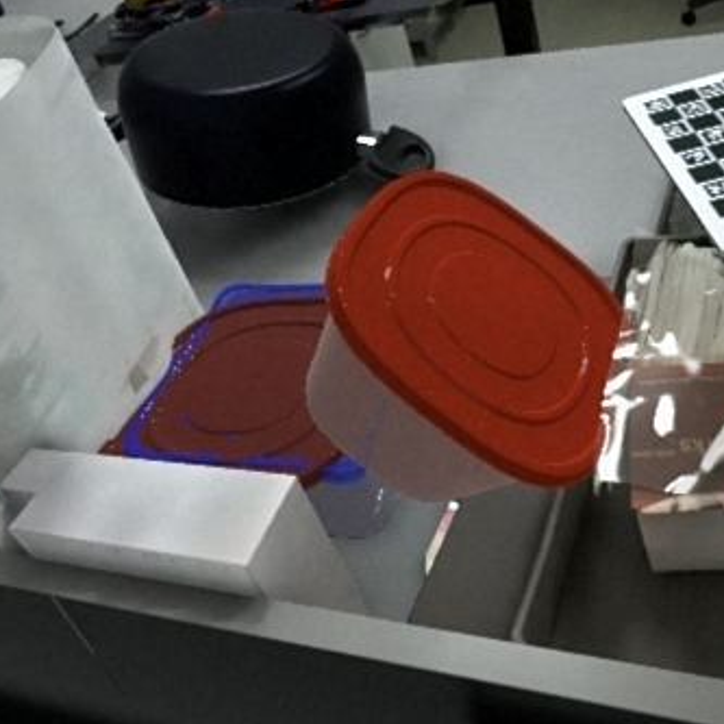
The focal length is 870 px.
Quick sanity check: the black pot at [211, 133] more than 40 cm out from the camera? Reply YES or NO.

YES

Which of the long white box at [161, 518] and the point at [505, 18] is at the front, depth-wise?

the long white box at [161, 518]

Depth-wise, the point at [440, 7] or the point at [505, 590]: which comes first?

the point at [505, 590]

Depth order question: does the point at [109, 531] come after the point at [414, 98] going away from the camera? Reply YES or NO.

NO

which one closer to camera, the point at [231, 177] or the point at [229, 651]?

the point at [229, 651]

Could you work out the distance between the long white box at [161, 518] and the black pot at [211, 133], in centimetres?

44.3 cm

